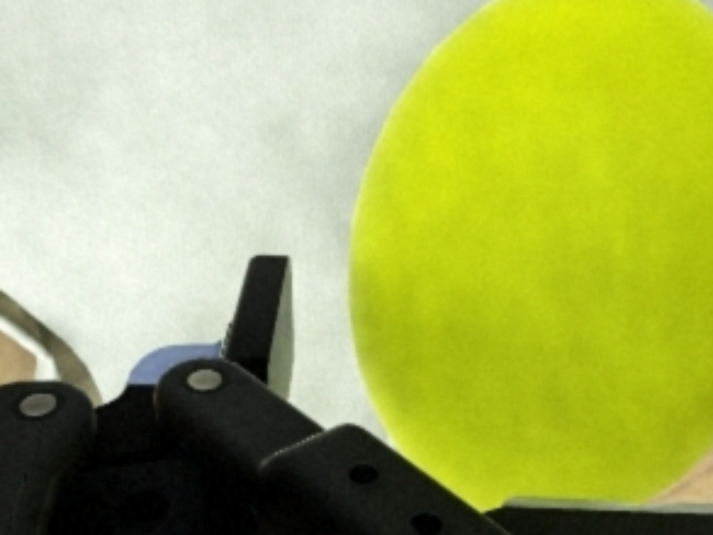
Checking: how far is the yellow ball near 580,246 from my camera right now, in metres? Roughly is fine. Roughly 0.12 metres.
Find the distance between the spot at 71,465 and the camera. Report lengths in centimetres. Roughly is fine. Roughly 10 centimetres.
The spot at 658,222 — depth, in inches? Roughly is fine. Roughly 4 inches.
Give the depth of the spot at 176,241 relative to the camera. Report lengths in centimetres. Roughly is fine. Roughly 19 centimetres.
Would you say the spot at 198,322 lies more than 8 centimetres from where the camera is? Yes.
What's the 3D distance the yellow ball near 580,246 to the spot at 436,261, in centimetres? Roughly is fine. Roughly 2 centimetres.
